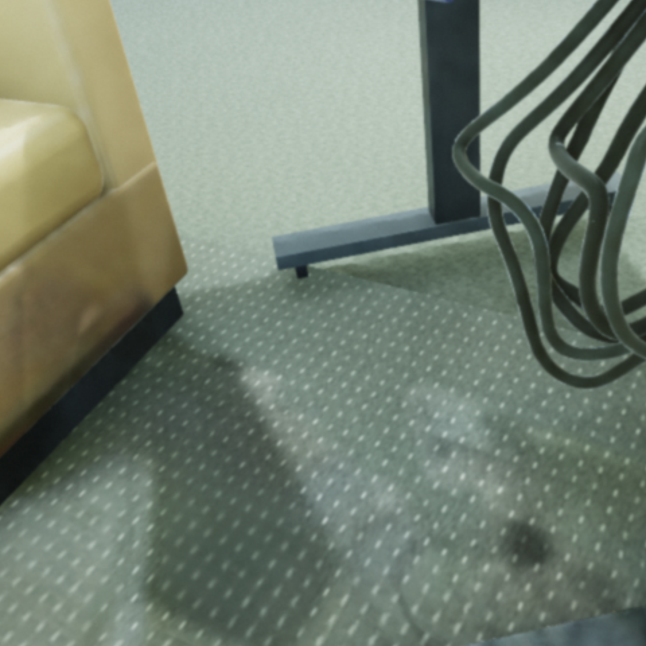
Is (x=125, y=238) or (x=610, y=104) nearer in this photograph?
(x=125, y=238)

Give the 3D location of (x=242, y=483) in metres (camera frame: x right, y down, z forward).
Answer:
(-0.105, 0.211, 0.987)

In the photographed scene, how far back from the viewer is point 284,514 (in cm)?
93.9

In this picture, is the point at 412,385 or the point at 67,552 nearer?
the point at 67,552

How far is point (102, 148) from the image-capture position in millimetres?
1020

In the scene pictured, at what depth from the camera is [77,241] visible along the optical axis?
1006mm

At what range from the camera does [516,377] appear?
106.7 centimetres

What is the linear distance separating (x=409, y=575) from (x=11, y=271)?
0.60m

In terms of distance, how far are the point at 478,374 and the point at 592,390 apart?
0.16 m

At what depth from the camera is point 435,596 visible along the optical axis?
82.6cm

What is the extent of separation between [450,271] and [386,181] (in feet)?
1.18

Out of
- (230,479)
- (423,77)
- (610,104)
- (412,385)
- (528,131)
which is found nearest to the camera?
(528,131)

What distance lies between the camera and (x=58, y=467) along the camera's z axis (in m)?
1.05

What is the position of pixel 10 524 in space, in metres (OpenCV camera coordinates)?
(-0.408, 0.262, 0.989)

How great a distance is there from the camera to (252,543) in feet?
3.00

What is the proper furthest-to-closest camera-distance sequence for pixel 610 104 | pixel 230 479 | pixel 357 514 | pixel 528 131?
pixel 610 104
pixel 230 479
pixel 357 514
pixel 528 131

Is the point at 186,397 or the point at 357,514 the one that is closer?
the point at 357,514

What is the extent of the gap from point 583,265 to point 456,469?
70.5 centimetres

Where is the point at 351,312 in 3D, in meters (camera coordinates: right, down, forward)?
(0.048, -0.017, 1.233)

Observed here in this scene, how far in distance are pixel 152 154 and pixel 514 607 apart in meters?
0.78

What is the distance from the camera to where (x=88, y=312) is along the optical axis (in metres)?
1.05

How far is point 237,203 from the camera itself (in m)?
1.59

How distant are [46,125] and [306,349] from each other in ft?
1.61
